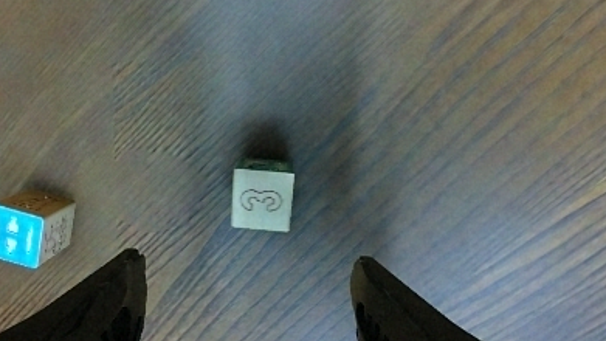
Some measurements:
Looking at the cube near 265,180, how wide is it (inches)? 1 inch
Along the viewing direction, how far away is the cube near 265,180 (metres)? 0.17 metres
